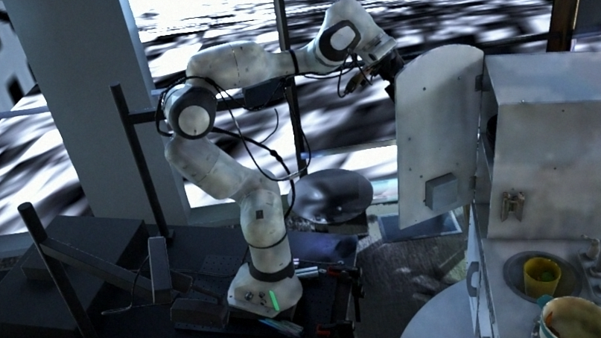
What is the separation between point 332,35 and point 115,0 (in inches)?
64.07

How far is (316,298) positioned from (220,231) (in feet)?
1.609

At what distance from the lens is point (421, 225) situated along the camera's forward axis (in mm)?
3165

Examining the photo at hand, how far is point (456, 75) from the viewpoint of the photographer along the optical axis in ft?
4.426

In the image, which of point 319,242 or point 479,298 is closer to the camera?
point 479,298

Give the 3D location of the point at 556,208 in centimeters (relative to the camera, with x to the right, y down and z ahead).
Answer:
(59.8, 9.1, 127.2)

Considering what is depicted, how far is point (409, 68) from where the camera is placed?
4.212 feet

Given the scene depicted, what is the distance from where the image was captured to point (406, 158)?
1423mm

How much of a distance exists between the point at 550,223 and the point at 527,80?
0.351 metres

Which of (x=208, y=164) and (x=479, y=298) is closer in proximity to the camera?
(x=208, y=164)

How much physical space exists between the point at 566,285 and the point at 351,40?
75.7 cm

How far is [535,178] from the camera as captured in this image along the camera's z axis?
4.050 ft

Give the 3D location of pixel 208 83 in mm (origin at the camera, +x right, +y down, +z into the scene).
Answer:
(-211, -195, 1238)

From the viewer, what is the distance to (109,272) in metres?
1.193

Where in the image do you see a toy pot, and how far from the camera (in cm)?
[567, 313], 110.1 cm

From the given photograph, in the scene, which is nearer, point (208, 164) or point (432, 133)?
point (208, 164)

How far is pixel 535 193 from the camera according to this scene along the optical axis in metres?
1.257

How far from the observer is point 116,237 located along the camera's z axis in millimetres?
1865
